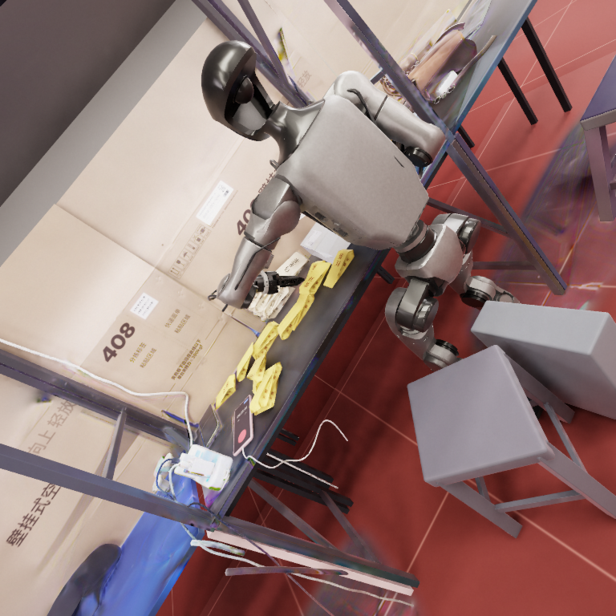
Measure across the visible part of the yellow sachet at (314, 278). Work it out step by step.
Actual size ≈ 12.3 cm
Edge pixels: (304, 294), (326, 262)
Apparent size = √((326 − 304)² + (294 − 262)²) = 39 px
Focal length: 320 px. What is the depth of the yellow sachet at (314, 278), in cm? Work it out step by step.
Depth = focal length × actual size ÷ apparent size = 320 × 12.3 ÷ 39 = 100.9 cm
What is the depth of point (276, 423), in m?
0.749
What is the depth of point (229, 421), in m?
0.922
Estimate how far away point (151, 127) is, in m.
0.935
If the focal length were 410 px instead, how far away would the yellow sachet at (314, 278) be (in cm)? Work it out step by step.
Depth = focal length × actual size ÷ apparent size = 410 × 12.3 ÷ 39 = 129.3 cm
